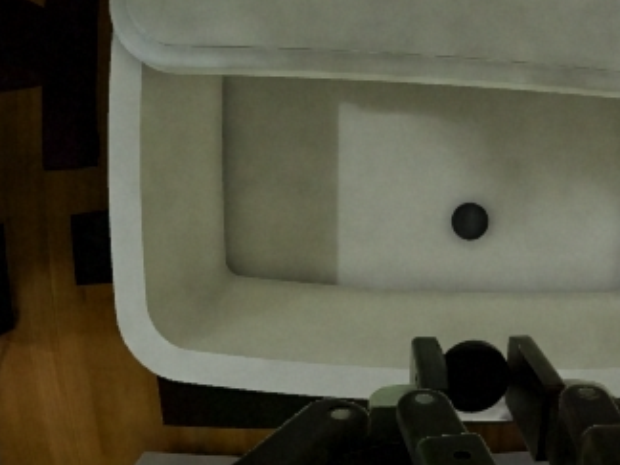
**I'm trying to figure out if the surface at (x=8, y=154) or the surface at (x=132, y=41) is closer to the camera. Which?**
The surface at (x=132, y=41).

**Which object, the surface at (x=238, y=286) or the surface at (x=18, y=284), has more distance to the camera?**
The surface at (x=18, y=284).

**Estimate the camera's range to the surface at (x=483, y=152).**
42 cm.

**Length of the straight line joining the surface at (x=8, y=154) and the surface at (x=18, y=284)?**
23 cm.

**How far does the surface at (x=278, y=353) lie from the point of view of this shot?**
33 cm.

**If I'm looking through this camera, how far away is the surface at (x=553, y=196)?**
42 cm.

